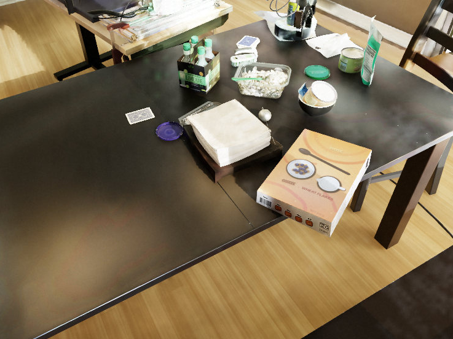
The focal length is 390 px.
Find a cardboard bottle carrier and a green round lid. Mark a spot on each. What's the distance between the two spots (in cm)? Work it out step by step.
Cardboard bottle carrier: at (198, 75), depth ≈ 137.5 cm
Green round lid: at (321, 72), depth ≈ 144.8 cm
Gap in the image plane ≈ 45.7 cm
Depth gap = 144.8 - 137.5 = 7.3 cm
Straight-line distance = √(gap in the image plane² + depth gap²) = √(45.7² + 7.3²) = 46.3 cm
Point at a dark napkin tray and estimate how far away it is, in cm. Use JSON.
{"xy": [200, 150], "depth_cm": 114.0}
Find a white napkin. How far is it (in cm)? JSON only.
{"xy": [331, 42], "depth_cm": 161.3}
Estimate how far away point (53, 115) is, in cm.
138.3
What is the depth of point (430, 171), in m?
1.41
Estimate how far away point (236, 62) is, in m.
1.52
